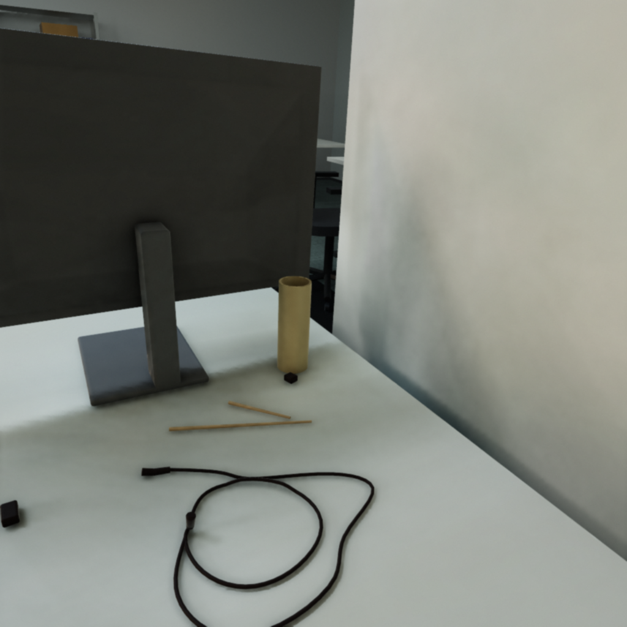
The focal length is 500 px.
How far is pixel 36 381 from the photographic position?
680 millimetres

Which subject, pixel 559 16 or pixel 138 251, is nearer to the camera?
pixel 559 16

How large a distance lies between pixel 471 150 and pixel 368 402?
0.340 metres

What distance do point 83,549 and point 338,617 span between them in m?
0.229

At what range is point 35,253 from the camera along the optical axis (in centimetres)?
56.4

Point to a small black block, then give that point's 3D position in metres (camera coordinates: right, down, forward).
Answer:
(12, 509), at (-0.279, 0.182, 0.461)

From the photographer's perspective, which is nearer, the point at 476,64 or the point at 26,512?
the point at 26,512

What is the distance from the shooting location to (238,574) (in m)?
0.421

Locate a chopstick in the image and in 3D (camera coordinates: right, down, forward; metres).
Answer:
(173, 428), at (-0.166, 0.137, 0.591)

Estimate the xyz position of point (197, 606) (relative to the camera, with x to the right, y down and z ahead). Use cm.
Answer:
(-9.2, 23.2, 39.3)

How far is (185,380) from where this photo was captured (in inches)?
26.75

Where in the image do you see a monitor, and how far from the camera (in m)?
(210,204), 0.656 m

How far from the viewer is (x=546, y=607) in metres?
0.406

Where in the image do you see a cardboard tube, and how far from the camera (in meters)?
[295, 300], 0.682 meters

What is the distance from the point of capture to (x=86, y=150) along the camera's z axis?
55.8cm

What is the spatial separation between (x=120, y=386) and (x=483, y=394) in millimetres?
469

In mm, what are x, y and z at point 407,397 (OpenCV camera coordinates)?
(130, 115, 686)

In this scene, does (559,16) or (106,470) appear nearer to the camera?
(559,16)

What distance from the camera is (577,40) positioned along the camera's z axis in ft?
1.475

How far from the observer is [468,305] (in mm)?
619

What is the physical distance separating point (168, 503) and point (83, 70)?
0.471 m
